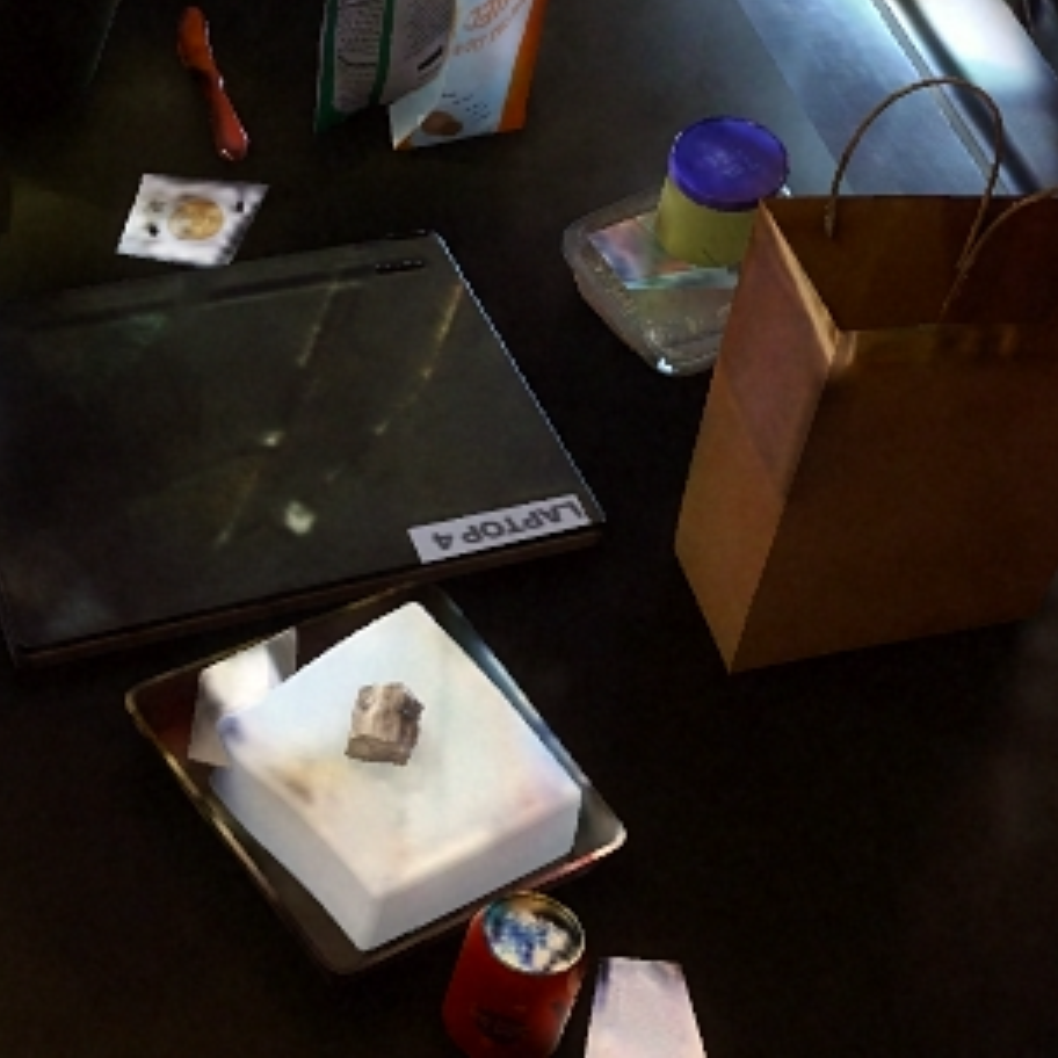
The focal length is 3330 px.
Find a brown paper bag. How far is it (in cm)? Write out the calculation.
Pixel: (976, 370)
Edge pixels: (769, 664), (1003, 195)
Apparent size = sqrt((1003 - 769)^2 + (664 - 195)^2) = 524 px
Real size ≈ 32.4 cm
Depth = focal length * real size / apparent size = 3330 * 32.4 / 524 = 205.9 cm
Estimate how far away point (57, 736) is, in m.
2.008
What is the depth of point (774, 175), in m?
2.242
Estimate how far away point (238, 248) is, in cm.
233.7
